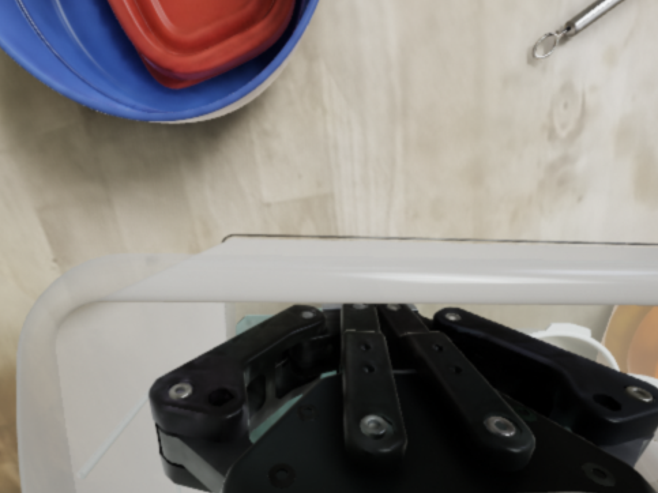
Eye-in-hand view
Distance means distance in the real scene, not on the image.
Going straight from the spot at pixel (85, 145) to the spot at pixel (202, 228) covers 59 mm.
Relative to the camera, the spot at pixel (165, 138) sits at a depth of 162 mm.
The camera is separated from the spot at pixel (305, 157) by 173 mm.
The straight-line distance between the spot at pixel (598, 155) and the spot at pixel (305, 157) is 138 mm.
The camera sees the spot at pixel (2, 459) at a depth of 183 mm.
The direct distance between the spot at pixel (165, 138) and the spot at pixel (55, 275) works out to 86 mm.
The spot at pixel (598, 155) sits 192 mm from the camera.
